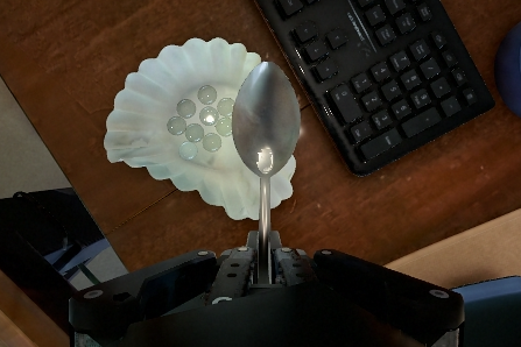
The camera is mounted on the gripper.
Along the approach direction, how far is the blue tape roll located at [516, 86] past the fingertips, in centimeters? Approximately 7.8 cm
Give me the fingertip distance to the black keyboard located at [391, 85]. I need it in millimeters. Approximately 183 mm
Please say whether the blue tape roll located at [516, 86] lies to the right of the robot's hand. Yes
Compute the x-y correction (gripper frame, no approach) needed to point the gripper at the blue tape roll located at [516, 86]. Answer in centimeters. 22.9 cm right and 12.2 cm up
